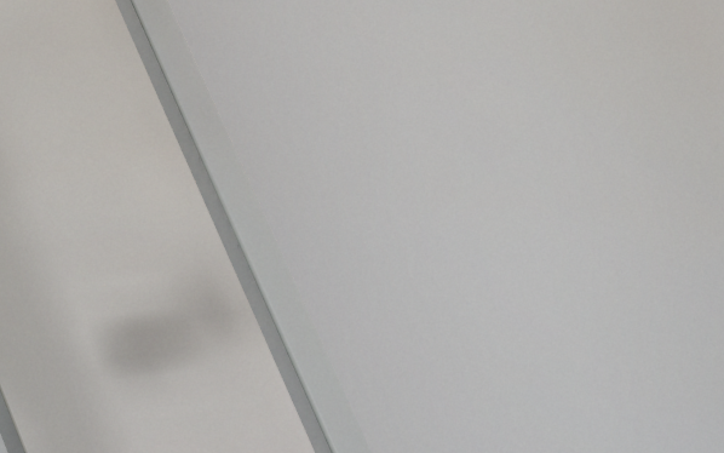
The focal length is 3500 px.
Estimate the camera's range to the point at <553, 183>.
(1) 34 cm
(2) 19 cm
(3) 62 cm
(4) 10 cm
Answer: 3
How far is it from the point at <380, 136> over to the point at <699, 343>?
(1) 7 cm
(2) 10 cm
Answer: 1
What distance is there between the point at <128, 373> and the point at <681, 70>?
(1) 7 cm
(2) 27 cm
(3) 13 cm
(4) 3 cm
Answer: 3
